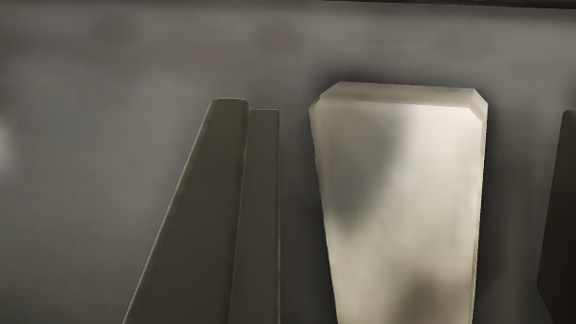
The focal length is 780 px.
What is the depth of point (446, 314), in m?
0.098
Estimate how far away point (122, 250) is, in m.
0.125
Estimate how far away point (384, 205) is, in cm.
9.8
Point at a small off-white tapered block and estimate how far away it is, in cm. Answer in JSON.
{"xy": [381, 177], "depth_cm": 9.7}
